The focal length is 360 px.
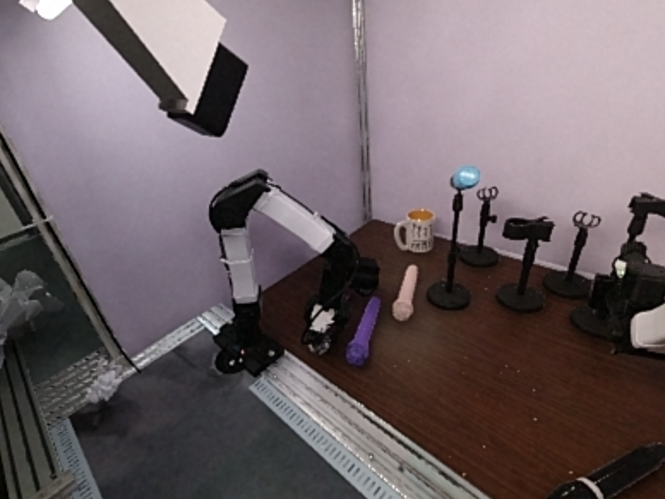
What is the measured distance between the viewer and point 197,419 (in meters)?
0.74

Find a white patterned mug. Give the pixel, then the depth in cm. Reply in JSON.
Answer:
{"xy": [422, 228], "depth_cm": 117.7}

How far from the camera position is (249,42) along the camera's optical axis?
0.91 m

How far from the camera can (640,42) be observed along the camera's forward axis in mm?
820

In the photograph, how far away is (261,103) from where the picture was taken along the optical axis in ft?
3.24

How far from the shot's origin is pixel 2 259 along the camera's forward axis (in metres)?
1.44

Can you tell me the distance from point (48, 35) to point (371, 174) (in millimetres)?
1068

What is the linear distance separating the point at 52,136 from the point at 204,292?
542 millimetres

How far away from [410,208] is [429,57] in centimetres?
50.2

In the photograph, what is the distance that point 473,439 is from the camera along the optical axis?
0.69 m

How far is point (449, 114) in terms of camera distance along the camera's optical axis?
1.13 meters

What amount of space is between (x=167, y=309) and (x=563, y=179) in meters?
1.12

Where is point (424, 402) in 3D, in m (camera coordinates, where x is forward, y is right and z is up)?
(0.754, 0.179, -0.310)

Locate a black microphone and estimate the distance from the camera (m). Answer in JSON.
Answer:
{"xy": [607, 484], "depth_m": 0.585}

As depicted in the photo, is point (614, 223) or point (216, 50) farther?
point (614, 223)

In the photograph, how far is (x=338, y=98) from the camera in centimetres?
121.9

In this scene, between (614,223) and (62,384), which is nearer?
(62,384)

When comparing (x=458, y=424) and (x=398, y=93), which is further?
(x=398, y=93)

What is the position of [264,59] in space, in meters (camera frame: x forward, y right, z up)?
(0.958, -0.190, 0.518)
